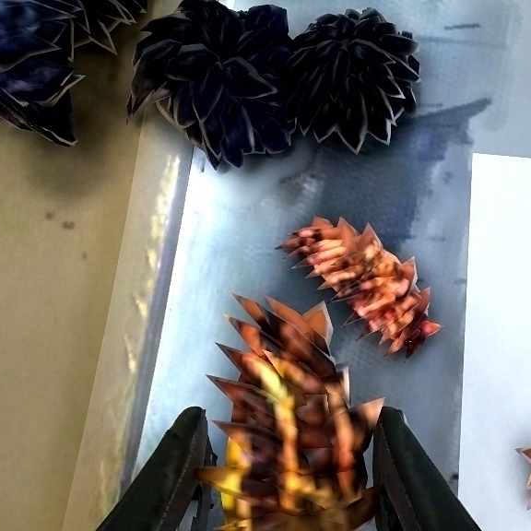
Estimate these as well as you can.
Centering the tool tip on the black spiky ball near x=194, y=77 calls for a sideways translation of 3.7 cm to the left.
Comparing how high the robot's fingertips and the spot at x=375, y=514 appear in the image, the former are higher.
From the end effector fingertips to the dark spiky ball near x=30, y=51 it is 15.3 cm.
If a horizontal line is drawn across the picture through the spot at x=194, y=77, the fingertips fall below it.
